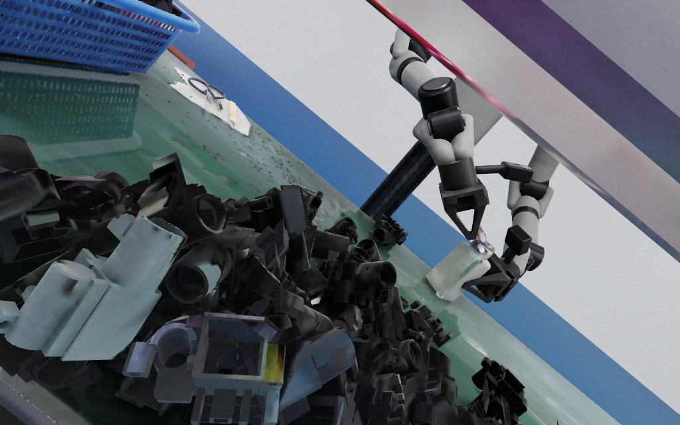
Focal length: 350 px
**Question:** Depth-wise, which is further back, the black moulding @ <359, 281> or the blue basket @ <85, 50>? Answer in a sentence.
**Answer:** The blue basket is further away.

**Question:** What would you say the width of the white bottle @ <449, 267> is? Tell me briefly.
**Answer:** 56 mm wide.

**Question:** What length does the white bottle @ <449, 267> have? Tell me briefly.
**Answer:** Somewhere around 105 mm.

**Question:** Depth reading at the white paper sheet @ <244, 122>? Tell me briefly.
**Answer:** About 692 mm from the camera.

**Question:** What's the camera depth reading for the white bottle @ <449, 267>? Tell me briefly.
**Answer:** About 643 mm from the camera.

